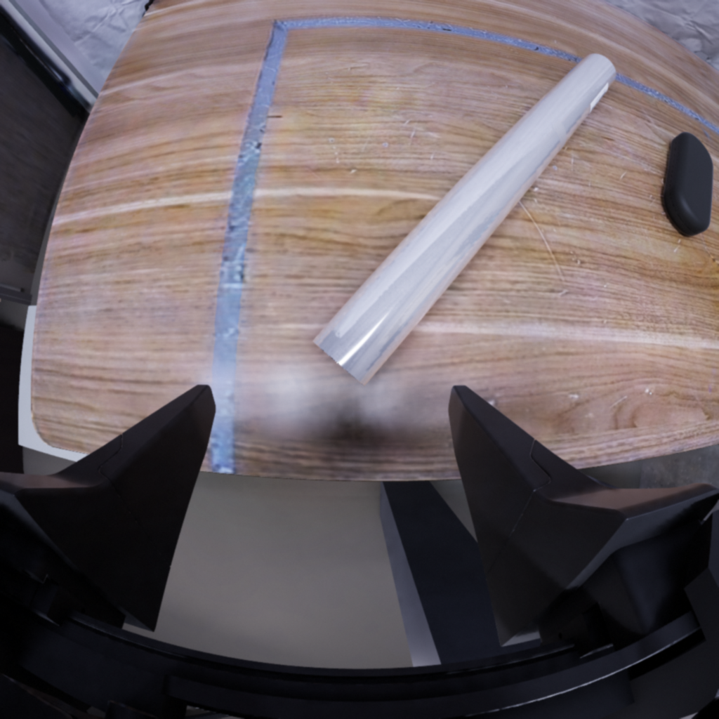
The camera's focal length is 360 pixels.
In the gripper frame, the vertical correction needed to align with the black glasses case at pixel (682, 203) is 83mm up.
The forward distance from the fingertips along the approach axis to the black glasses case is 201mm.
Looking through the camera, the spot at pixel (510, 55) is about 277mm away.
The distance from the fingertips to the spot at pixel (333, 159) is 232mm.
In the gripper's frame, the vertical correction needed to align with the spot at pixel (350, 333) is 27mm down.
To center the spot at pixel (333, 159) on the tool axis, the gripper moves 11mm left and 73mm up.
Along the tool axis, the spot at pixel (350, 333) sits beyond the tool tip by 101mm.
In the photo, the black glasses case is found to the right of the gripper.
